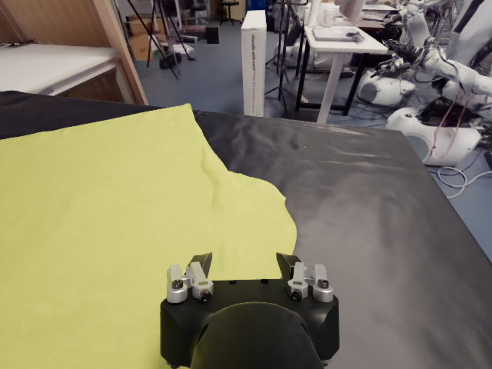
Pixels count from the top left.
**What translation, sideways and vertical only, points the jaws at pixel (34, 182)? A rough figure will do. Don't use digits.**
thirty-seven centimetres left, eight centimetres up

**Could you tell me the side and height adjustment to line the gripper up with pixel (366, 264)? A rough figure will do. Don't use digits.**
sixteen centimetres right, three centimetres down

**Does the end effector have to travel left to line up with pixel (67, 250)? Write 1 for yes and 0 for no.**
1

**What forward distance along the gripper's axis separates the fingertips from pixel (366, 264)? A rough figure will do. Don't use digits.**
four centimetres

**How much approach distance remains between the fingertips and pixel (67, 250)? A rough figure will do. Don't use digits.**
seven centimetres

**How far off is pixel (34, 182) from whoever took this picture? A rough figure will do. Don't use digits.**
thirty-eight centimetres

